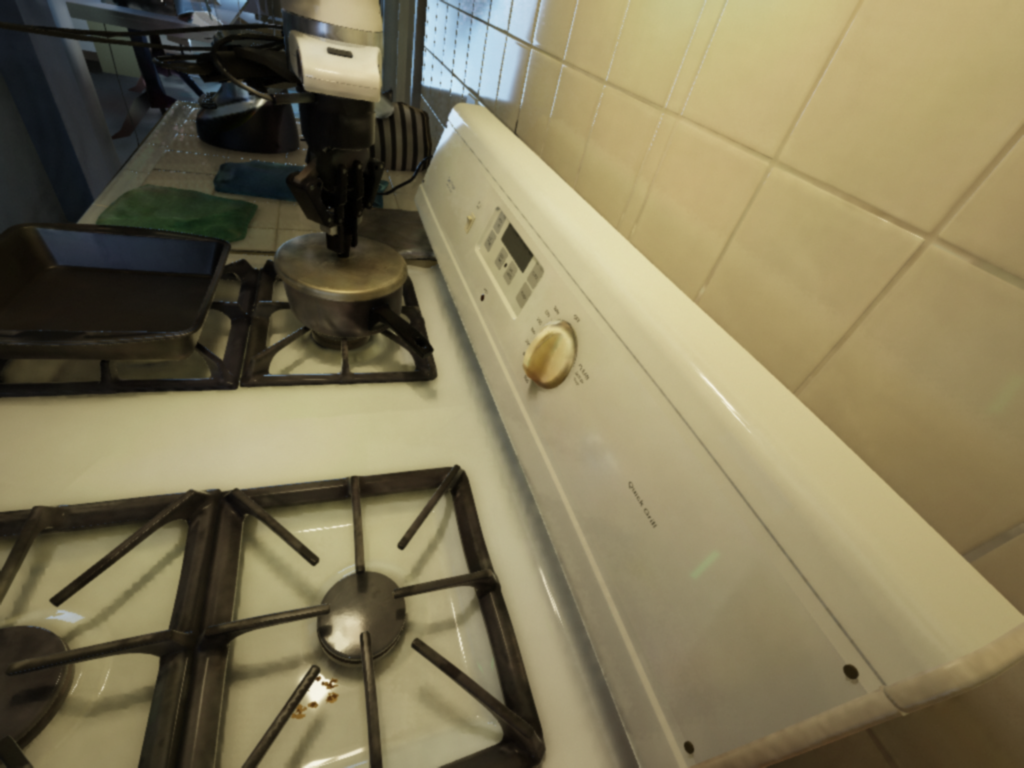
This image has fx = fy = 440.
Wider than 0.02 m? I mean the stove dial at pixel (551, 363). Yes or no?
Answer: yes
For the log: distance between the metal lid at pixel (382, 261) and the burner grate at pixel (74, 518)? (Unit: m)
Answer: 0.397 m
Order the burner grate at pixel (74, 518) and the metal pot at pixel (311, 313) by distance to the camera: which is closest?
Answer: the burner grate
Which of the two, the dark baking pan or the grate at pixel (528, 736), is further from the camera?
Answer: the dark baking pan
